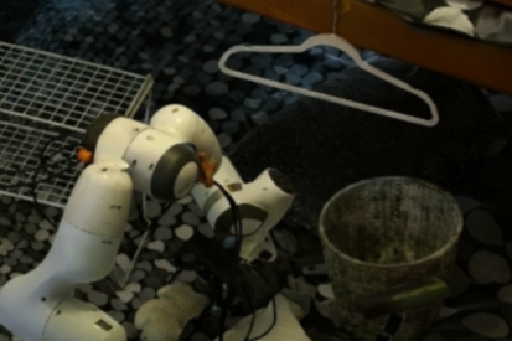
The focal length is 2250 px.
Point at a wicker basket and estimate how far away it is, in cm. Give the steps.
Pixel: (361, 278)
Opposite edges: (328, 272), (458, 240)
Size in pixels = sqrt((458 - 328)**2 + (272 - 240)**2) = 134 px
Physical size ~ 26.6 cm
Depth = focal length * physical size / size in pixels = 2250 * 26.6 / 134 = 446.6 cm
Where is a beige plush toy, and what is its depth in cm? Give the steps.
Pixel: (171, 310)
Opposite edges: (150, 300), (183, 329)
Size in pixels = sqrt((183 - 150)**2 + (329 - 300)**2) = 44 px
Physical size ~ 8.8 cm
Depth = focal length * physical size / size in pixels = 2250 * 8.8 / 44 = 450.0 cm
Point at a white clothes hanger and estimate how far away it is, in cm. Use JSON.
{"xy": [339, 44], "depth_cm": 424.6}
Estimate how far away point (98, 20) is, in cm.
534.2
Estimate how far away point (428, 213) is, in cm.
453.9
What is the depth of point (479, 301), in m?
4.634
